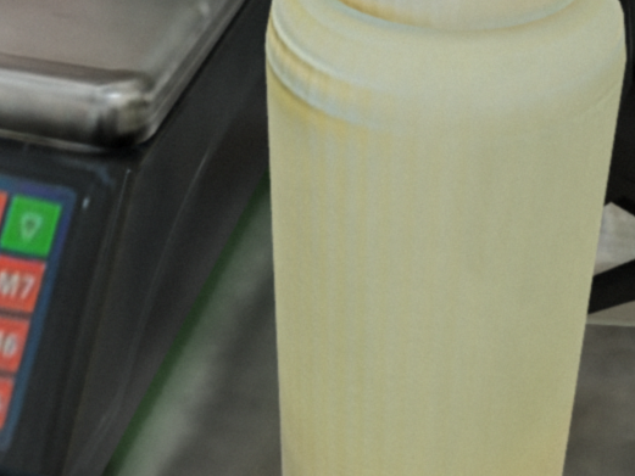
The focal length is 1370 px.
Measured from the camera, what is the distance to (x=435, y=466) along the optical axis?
0.325 m

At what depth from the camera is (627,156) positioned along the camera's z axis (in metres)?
0.374

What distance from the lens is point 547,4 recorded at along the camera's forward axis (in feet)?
0.875

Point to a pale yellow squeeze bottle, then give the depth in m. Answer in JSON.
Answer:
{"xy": [471, 135], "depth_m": 0.266}

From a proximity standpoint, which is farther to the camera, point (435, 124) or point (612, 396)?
point (612, 396)

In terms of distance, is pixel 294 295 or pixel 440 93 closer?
pixel 440 93

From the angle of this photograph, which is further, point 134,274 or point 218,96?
point 218,96

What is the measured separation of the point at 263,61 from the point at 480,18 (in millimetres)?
245

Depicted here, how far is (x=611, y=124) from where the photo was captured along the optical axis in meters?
0.289

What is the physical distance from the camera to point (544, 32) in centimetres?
26.6

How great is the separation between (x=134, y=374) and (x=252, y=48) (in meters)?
0.129

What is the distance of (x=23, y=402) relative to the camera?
1.247ft

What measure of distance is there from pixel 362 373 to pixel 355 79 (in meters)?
0.076

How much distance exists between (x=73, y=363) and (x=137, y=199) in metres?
0.051

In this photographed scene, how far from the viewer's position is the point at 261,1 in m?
0.482

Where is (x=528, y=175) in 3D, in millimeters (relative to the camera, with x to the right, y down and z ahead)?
(42, -12, 275)

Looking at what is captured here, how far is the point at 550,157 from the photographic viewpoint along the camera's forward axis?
0.902 feet

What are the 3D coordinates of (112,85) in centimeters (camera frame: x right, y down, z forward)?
(-5.8, -4.3, 38.5)
